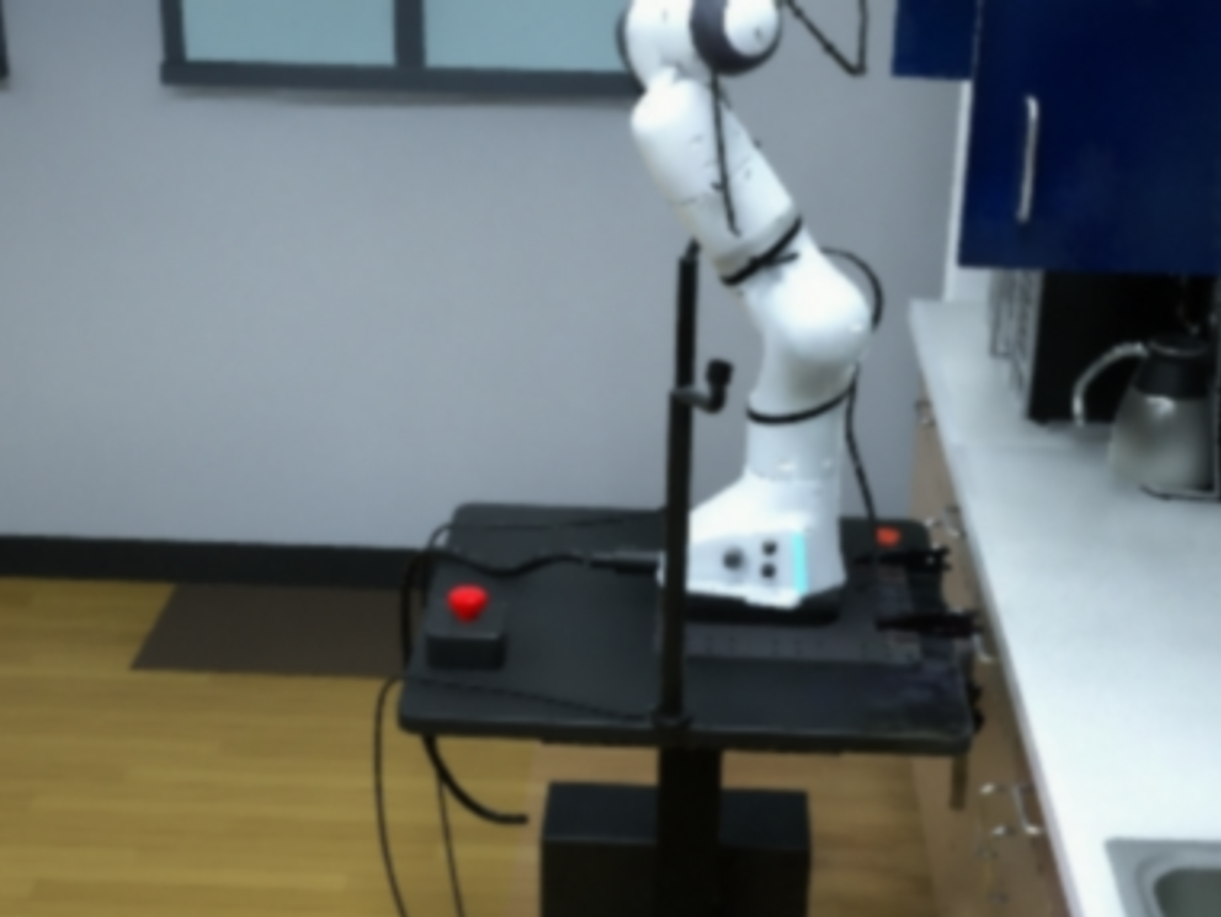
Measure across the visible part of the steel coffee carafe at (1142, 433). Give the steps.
Real size: about 20.0 cm
Edge pixels: (1142, 343), (1142, 486)
Apparent size = 486 - 343 = 143 px
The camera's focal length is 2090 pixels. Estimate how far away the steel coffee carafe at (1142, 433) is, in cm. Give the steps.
Distance = focal length * real size / apparent size = 2090 * 20.0 / 143 = 292.3 cm
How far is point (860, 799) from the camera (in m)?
3.852
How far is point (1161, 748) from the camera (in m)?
2.287
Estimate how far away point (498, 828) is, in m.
3.735
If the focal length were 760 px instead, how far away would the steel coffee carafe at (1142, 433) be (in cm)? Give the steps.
Distance = focal length * real size / apparent size = 760 * 20.0 / 143 = 106.3 cm
